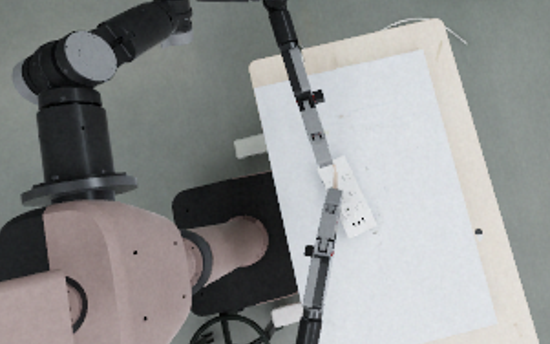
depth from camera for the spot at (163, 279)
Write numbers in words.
Eighty-two centimetres
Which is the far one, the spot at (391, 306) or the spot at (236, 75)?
The spot at (236, 75)
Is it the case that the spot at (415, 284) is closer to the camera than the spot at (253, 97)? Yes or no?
Yes
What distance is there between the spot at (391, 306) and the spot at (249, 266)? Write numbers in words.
Seventy centimetres
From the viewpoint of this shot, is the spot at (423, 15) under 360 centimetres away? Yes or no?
Yes
